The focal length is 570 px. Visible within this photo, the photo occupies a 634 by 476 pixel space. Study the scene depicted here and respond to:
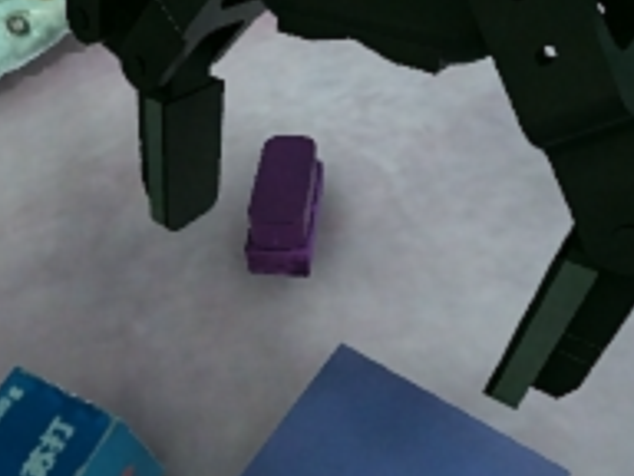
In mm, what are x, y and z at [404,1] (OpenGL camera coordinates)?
(12, 36, -96)

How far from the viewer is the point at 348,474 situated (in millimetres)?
160

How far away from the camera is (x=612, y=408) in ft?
0.81

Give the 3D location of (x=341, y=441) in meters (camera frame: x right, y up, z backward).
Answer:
(0.005, -0.059, -0.165)

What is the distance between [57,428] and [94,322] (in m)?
0.09

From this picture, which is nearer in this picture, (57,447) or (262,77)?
(57,447)

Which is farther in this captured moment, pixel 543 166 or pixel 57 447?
pixel 543 166

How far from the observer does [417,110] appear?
0.36 metres

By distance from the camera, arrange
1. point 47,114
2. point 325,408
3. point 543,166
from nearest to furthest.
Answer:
1. point 325,408
2. point 543,166
3. point 47,114

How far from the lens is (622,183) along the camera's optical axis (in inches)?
3.61

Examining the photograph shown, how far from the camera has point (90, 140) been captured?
35.5 centimetres

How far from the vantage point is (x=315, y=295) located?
280 millimetres

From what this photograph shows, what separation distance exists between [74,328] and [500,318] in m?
0.20

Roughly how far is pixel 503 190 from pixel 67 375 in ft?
0.78

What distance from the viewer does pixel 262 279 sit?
0.938 feet

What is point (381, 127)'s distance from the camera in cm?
35.2

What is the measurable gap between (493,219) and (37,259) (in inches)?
9.45
